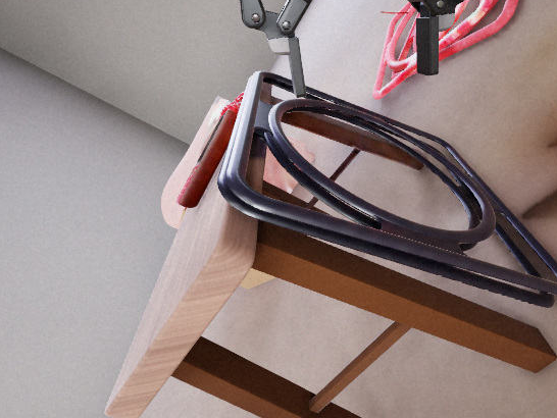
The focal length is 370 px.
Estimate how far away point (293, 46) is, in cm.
23.2
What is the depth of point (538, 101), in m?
0.472
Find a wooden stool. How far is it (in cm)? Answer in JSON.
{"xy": [207, 250], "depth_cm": 23.6}
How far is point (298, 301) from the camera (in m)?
0.777
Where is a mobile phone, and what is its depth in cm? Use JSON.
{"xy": [202, 168], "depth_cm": 40.5}
